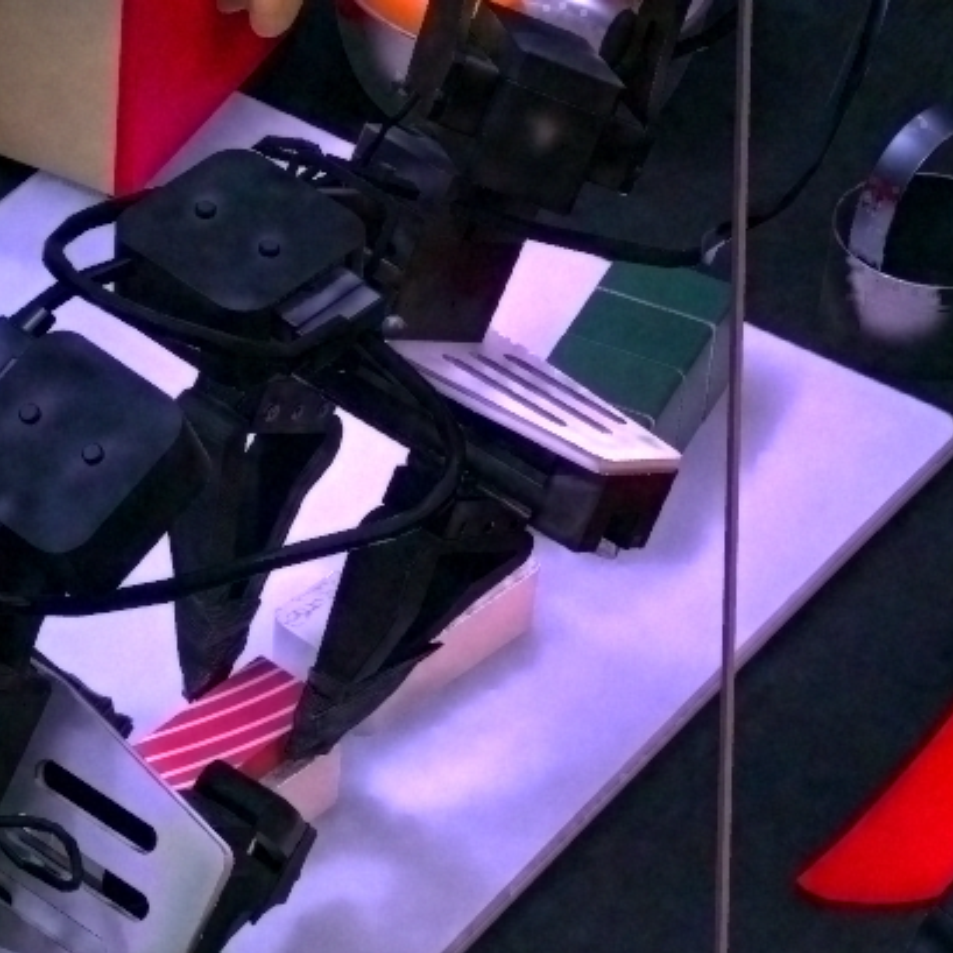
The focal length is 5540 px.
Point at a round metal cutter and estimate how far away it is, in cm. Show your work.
Position in the image: (940, 348)
Endpoints: (908, 379), (952, 98)
Apparent span = √((952 - 908)² + (379 - 98)²) = 284 px
Real span ≈ 8.3 cm
Distance = focal length · real span / apparent span = 5540 · 8.3 / 284 = 161.9 cm
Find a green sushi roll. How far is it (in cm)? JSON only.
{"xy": [604, 311], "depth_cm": 154.6}
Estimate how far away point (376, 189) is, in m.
1.32
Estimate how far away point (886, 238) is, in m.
1.58
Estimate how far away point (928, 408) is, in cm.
158.6
